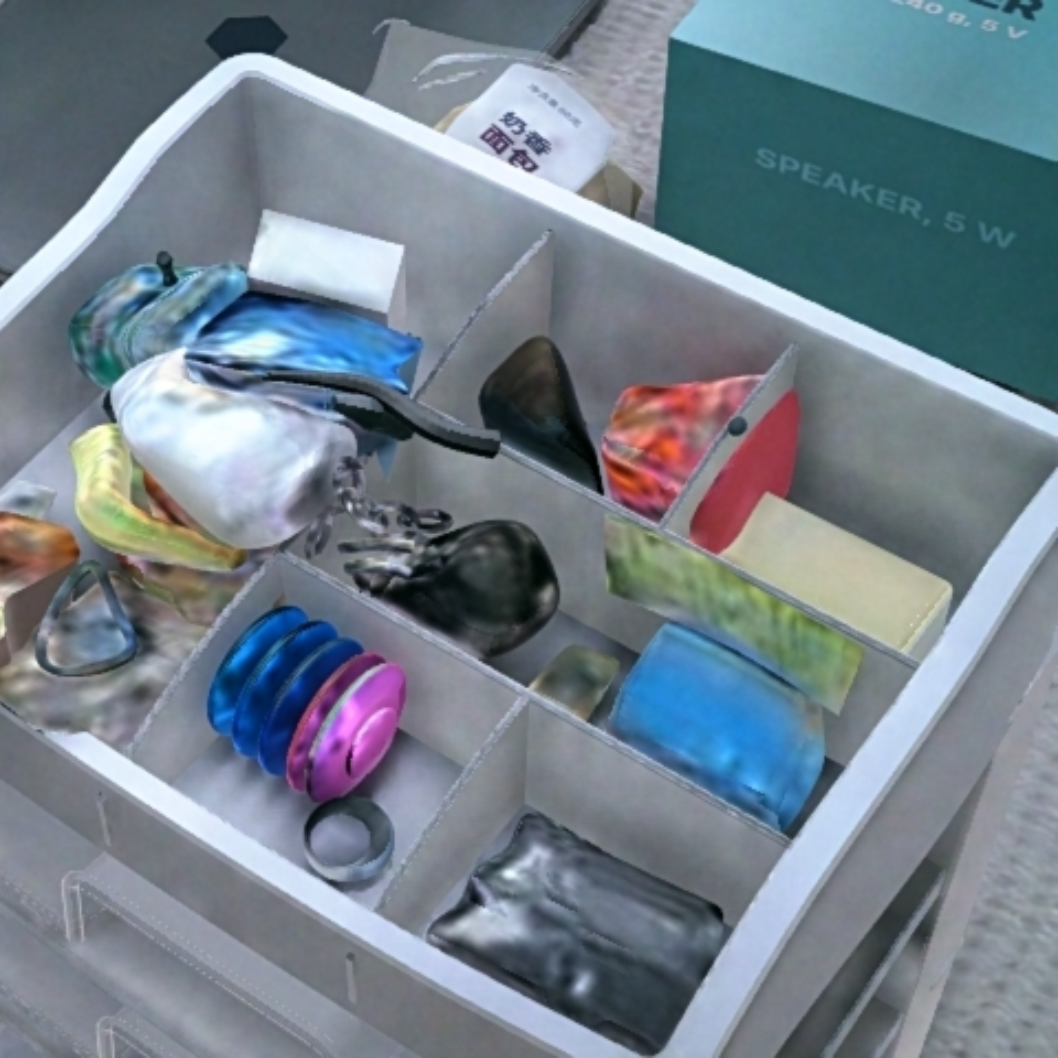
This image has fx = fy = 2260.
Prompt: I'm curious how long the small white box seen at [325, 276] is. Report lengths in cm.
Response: I'd put the small white box seen at [325, 276] at 3.2 cm.

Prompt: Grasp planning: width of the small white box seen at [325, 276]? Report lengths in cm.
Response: Maybe 1.5 cm.

